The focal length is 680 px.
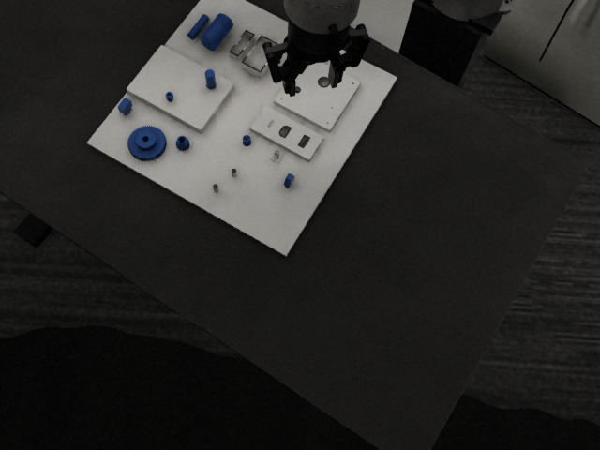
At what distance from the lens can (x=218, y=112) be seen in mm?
1153

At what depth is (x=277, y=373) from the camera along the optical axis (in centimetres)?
100.7

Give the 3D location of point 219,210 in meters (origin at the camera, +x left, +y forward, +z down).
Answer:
(0.129, 1.090, -0.023)

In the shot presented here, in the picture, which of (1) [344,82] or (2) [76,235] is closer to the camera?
(2) [76,235]

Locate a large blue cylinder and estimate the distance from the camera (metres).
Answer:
(222, 28), 1.180 metres

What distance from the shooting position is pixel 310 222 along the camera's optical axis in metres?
1.094

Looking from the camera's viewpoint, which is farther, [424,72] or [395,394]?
[424,72]

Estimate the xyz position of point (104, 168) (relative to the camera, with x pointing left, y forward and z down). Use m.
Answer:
(0.321, 1.116, -0.093)

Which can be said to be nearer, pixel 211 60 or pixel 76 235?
pixel 76 235

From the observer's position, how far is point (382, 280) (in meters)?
1.064

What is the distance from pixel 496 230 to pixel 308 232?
30.4 cm

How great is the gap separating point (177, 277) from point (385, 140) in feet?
1.366

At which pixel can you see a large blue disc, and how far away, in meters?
(146, 146), 1.103 meters

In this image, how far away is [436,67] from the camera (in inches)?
54.46

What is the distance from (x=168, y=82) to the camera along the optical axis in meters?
1.156

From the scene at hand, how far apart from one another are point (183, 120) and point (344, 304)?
40.4cm

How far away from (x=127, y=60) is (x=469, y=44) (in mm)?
627

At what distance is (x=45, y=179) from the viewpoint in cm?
110.5

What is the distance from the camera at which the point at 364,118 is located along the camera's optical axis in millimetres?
1159
